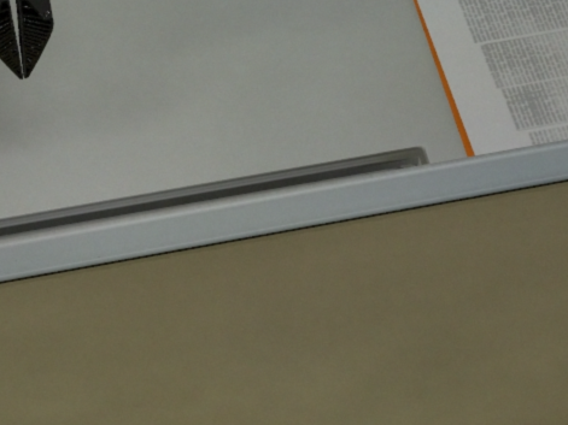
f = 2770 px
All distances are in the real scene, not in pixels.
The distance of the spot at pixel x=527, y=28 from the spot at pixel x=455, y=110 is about 0.4 feet.
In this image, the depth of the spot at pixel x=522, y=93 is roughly 7.9 feet.
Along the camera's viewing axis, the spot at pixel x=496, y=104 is 7.9 feet out.
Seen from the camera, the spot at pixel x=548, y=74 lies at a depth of 7.9 feet.
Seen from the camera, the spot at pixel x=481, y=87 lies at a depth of 7.9 feet.
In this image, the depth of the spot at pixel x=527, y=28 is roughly 8.0 feet.
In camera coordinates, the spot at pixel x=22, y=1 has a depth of 7.3 feet.
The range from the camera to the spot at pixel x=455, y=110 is 7.9 feet.
